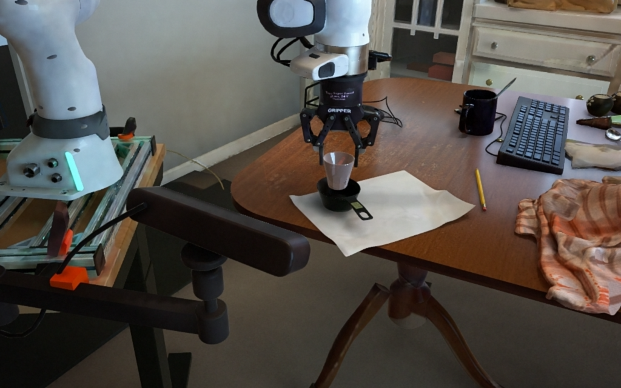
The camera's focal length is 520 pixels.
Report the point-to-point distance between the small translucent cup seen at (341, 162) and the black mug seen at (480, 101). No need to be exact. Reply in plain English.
They're about 48 cm apart.
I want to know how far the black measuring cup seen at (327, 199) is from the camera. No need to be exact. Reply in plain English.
It's about 96 cm away.
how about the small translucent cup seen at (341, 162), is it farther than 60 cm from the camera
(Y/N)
Y
